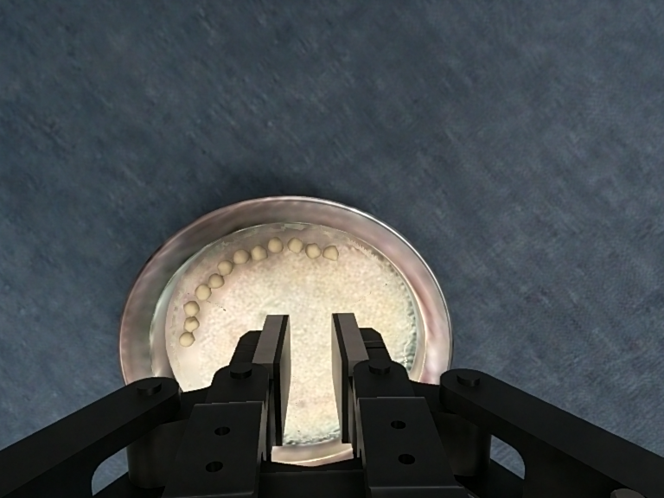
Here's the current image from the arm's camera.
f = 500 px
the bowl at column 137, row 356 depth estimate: 0.206 m.
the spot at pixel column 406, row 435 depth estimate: 0.080 m.
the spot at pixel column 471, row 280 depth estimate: 0.246 m.
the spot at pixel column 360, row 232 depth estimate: 0.196 m.
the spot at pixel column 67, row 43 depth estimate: 0.207 m.
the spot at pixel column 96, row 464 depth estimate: 0.088 m.
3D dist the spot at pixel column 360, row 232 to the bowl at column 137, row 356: 0.104 m.
